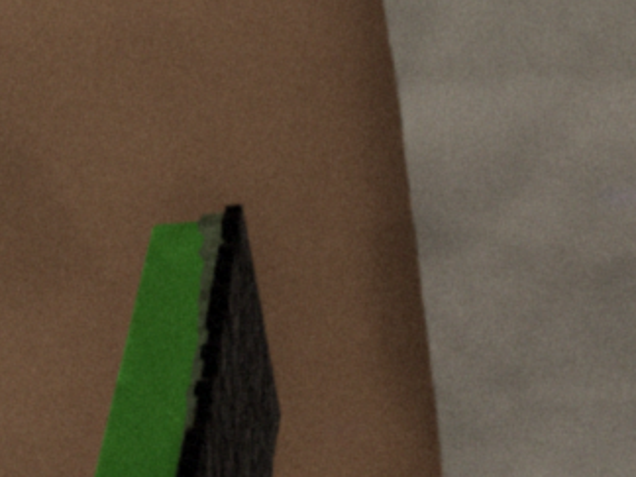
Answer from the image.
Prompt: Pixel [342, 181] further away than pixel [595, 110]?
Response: yes

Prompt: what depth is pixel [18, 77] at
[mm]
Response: The camera is 183 mm from pixel [18, 77].

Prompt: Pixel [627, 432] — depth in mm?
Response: Its depth is about 171 mm.

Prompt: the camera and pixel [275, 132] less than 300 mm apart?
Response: yes

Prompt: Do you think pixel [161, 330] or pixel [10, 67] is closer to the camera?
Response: Pretty sure it's pixel [161, 330].

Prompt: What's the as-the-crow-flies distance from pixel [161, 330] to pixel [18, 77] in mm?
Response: Estimated: 49 mm.

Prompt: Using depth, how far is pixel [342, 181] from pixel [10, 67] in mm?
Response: Looks like 36 mm.

